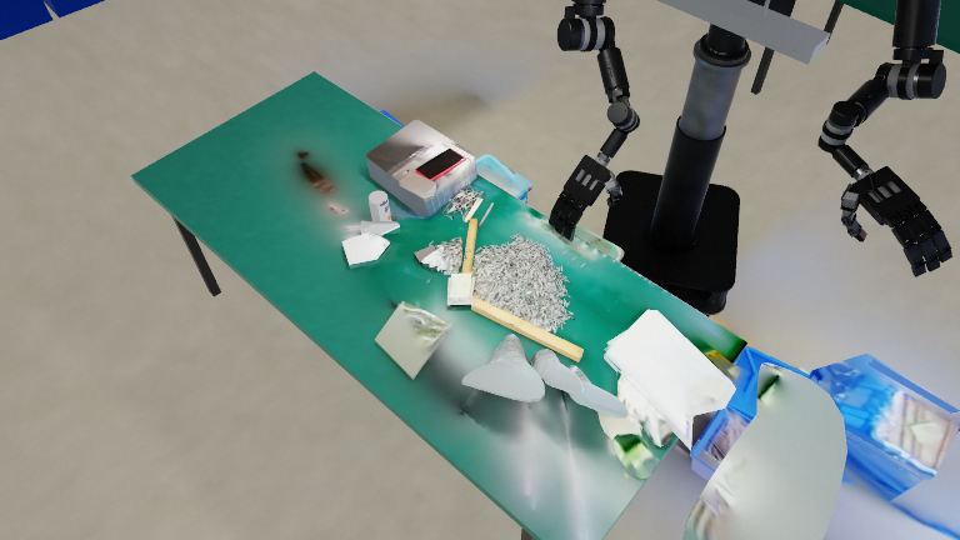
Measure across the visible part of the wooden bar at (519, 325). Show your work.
True size ≈ 37.7 cm
Edges: (473, 303), (581, 356)
Apparent size = √((581 − 473)² + (356 − 303)²) = 120 px
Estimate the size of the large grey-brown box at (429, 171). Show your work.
True size ≈ 33.4 cm
Edges: (387, 138), (456, 192)
Apparent size = √((456 − 387)² + (192 − 138)²) = 88 px
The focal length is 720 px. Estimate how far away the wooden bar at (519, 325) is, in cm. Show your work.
Depth = focal length × true size / apparent size = 720 × 37.7 / 120 = 226.2 cm
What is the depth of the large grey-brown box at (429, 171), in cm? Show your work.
Depth = focal length × true size / apparent size = 720 × 33.4 / 88 = 273.3 cm
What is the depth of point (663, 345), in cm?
216.5
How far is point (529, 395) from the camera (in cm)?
193.5
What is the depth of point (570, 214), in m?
2.375
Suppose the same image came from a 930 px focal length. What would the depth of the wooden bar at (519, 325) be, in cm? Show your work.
Depth = focal length × true size / apparent size = 930 × 37.7 / 120 = 292.2 cm
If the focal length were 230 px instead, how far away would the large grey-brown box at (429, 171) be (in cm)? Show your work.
Depth = focal length × true size / apparent size = 230 × 33.4 / 88 = 87.3 cm
